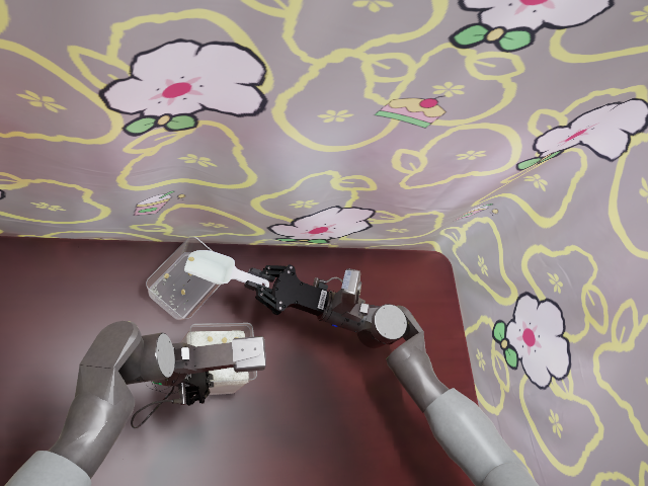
range to the white plastic scoop near (215, 261)	1.29 m
distance the white plastic scoop near (215, 261) to the spot at (32, 278)	0.32 m
the spot at (231, 336) → the spot at (314, 301) length	0.16 m
